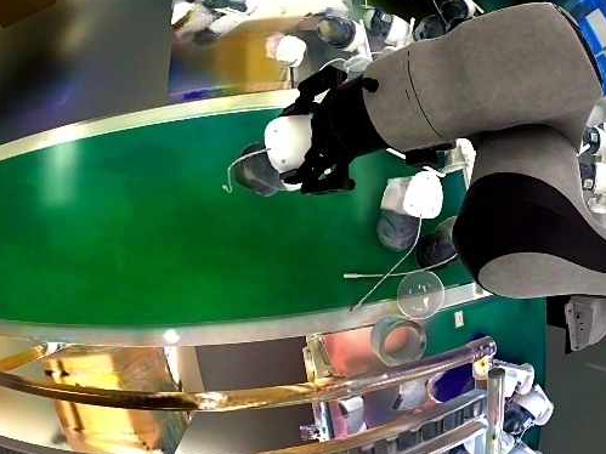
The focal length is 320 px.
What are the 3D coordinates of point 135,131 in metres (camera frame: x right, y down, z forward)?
(-0.378, -0.203, 0.614)

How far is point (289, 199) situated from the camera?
2.048 feet

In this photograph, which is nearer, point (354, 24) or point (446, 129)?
point (446, 129)

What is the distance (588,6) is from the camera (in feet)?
2.079

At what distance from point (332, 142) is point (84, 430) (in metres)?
1.020

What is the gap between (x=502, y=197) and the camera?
0.519 feet

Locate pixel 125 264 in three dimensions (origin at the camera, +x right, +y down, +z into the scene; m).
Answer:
(-0.375, 0.082, 0.594)

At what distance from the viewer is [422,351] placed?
55.2cm

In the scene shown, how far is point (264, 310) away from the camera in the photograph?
606 millimetres

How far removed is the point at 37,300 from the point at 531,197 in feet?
3.003

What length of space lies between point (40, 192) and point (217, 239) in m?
0.492

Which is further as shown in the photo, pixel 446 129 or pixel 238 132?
pixel 238 132

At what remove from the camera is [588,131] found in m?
0.590

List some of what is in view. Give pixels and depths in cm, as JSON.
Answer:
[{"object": "long box", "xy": [233, 11], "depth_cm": 66.4}, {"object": "clear round disc", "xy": [419, 305], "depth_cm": 58.4}]

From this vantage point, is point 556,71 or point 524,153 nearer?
point 556,71

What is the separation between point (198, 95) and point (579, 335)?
1223mm

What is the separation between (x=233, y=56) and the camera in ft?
2.470

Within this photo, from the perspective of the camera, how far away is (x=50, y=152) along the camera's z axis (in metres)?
0.597
